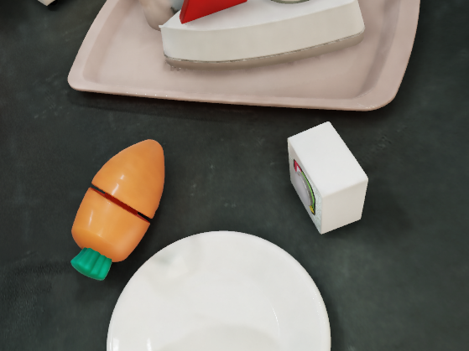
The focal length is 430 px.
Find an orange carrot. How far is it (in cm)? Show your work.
Position in the image: (98, 237)
Opposite edges: (73, 221), (129, 254)
Size in pixels = √((129 − 73)² + (254 − 221)²) = 65 px
Physical size ≈ 3.2 cm
Depth = focal length × physical size ÷ size in pixels = 430 × 3.2 ÷ 65 = 21.2 cm
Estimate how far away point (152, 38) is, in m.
0.315
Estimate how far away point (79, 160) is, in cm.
27.4
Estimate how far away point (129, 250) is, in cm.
21.5
